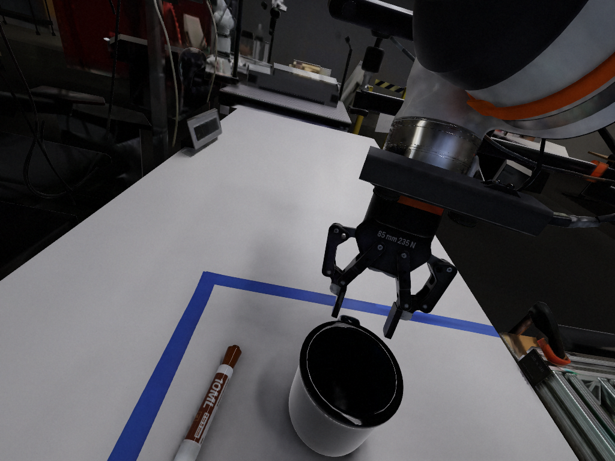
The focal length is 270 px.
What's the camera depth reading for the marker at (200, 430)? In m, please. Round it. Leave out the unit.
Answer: 0.26
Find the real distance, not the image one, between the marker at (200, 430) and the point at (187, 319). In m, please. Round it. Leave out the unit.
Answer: 0.14
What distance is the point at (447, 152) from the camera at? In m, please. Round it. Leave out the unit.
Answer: 0.24
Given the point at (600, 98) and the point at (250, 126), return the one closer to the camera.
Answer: point at (600, 98)
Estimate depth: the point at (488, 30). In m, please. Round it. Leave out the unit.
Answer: 0.13
